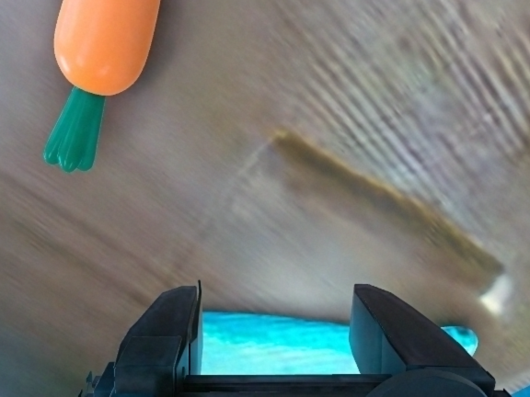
gripper-frame offset to the orange carrot?
a: 6.0 centimeters to the left / 8.5 centimeters up / 0.7 centimeters forward b: 6.0 centimeters to the right / 8.5 centimeters up / 0.7 centimeters forward c: 6.0 centimeters to the right / 8.5 centimeters down / 0.7 centimeters forward d: 6.0 centimeters to the left / 8.5 centimeters down / 0.7 centimeters forward
a: 6.0 centimeters to the left / 8.5 centimeters up / 0.7 centimeters forward

